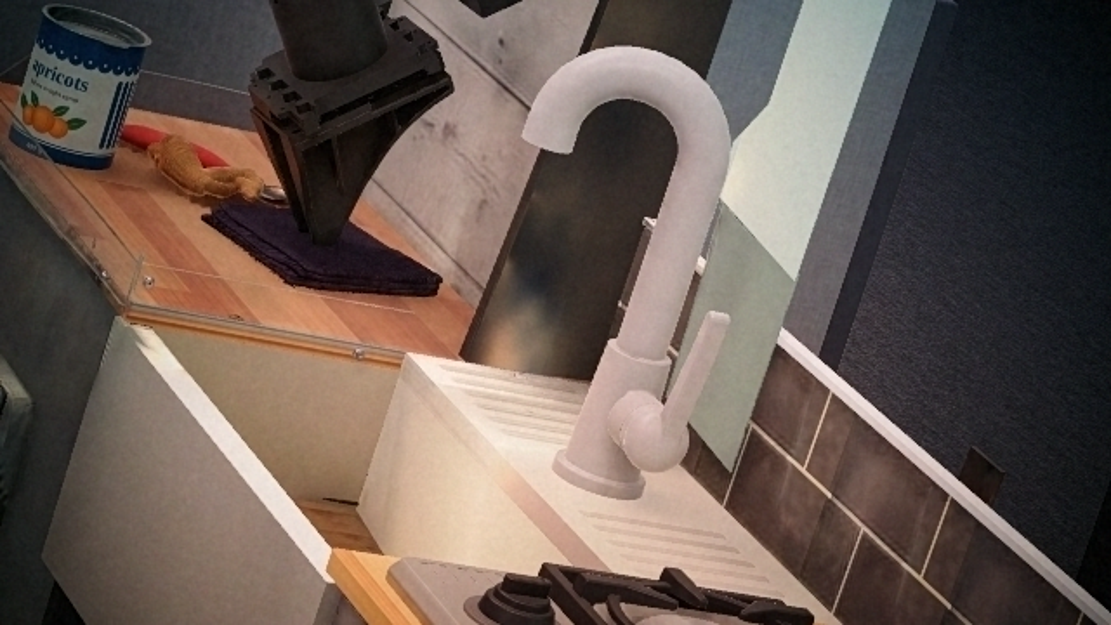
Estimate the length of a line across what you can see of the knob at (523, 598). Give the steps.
Actual size ≈ 3.0 cm
Edge pixels: (481, 598), (548, 598)
Size in pixels = 548 - 481 = 67 px
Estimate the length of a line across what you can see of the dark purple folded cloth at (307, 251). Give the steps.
Actual size ≈ 12.7 cm
Edge pixels: (222, 234), (442, 279)
Size in pixels = sqrt((442 - 222)^2 + (279 - 234)^2) = 225 px
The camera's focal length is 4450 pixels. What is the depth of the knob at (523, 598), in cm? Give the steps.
Distance from the camera = focal length * actual size / size in pixels = 4450 * 3.0 / 67 = 199.3 cm
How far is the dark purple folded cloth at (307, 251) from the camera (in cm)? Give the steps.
Distance from the camera = focal length * actual size / size in pixels = 4450 * 12.7 / 225 = 251.2 cm
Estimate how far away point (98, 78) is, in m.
2.540
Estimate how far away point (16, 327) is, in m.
2.524
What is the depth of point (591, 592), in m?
2.043
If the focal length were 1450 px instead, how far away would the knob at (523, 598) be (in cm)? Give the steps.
Distance from the camera = focal length * actual size / size in pixels = 1450 * 3.0 / 67 = 64.9 cm
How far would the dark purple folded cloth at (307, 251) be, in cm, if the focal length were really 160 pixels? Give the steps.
Distance from the camera = focal length * actual size / size in pixels = 160 * 12.7 / 225 = 9.0 cm
